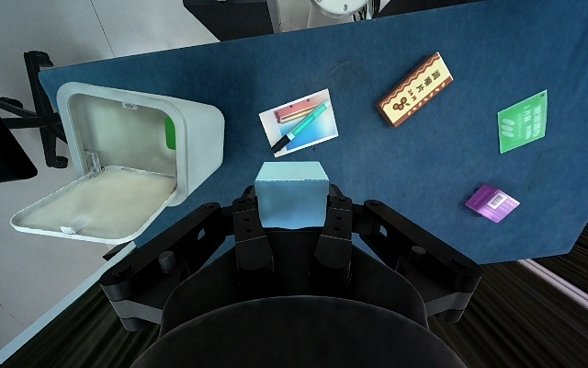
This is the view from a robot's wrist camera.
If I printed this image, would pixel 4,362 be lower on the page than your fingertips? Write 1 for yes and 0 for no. 1
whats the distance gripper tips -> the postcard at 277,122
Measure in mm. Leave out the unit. 254
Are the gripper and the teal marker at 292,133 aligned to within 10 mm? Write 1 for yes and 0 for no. 0
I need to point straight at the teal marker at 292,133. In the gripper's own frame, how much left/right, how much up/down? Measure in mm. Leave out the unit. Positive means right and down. [3, -21]
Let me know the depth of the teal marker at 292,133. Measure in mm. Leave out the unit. 362
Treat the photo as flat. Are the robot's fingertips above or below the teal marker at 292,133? below
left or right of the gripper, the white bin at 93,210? left
